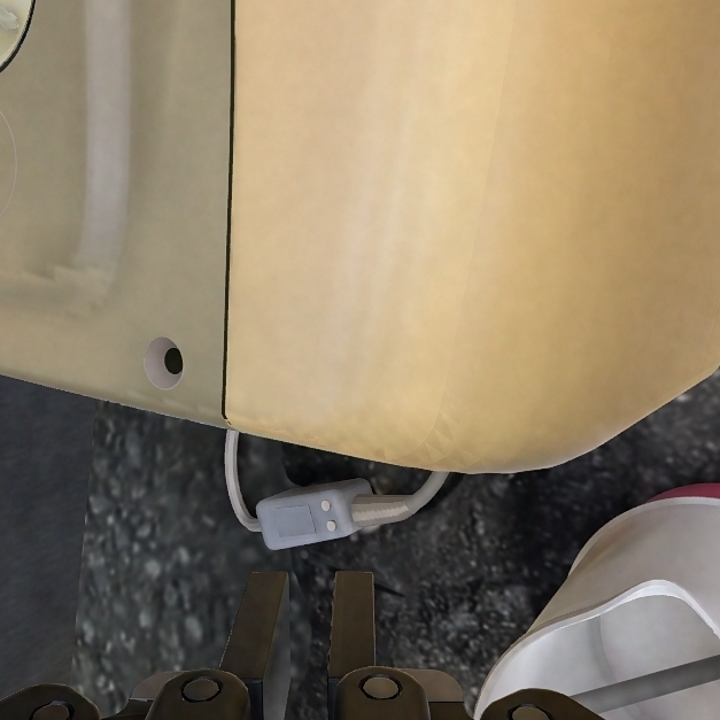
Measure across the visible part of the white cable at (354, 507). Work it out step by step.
Actual size ≈ 3.5 cm
Edges: (349, 480), (359, 529)
Size in pixels = √((359 - 349)² + (529 - 480)²) = 50 px
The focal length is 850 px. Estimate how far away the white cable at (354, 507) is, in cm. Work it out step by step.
Distance = focal length · actual size / size in pixels = 850 · 3.5 / 50 = 59.5 cm
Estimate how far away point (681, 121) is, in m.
0.229
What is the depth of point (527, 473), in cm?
53.5
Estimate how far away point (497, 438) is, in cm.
20.5
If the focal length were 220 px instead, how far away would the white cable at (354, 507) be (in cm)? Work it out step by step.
Distance = focal length · actual size / size in pixels = 220 · 3.5 / 50 = 15.4 cm
